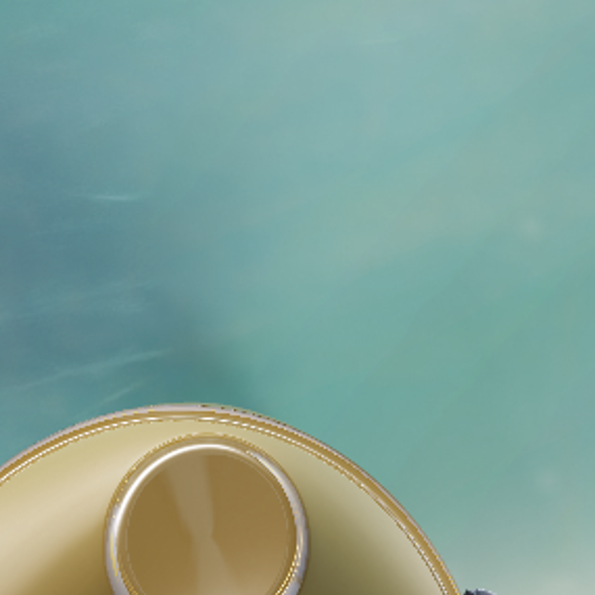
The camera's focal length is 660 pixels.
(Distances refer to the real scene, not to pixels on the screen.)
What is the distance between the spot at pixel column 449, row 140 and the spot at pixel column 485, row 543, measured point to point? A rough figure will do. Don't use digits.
Eleven centimetres.
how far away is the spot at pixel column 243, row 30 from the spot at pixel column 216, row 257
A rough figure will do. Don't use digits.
Seven centimetres.
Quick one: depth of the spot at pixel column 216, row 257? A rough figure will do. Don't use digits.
Nineteen centimetres.
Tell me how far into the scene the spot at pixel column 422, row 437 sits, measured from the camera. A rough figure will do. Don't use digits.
Nineteen centimetres.
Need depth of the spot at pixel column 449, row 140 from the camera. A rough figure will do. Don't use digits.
Twenty centimetres.
